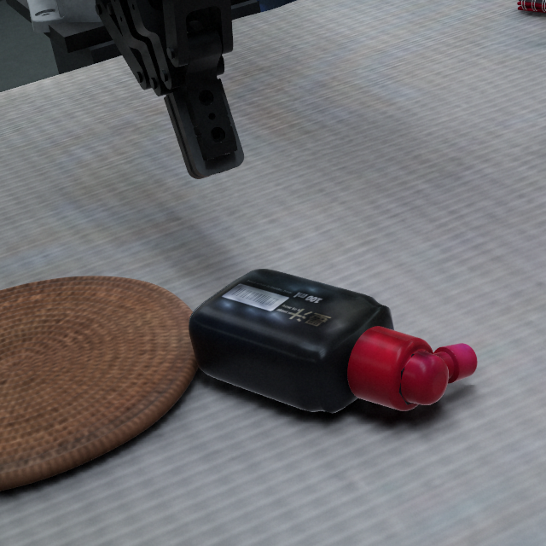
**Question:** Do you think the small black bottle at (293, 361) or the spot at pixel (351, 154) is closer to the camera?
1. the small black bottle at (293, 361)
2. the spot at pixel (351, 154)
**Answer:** 1

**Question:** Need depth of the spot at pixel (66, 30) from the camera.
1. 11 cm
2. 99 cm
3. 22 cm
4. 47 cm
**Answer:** 2

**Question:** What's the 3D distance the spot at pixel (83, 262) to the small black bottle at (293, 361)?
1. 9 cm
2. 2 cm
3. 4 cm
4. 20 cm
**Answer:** 4

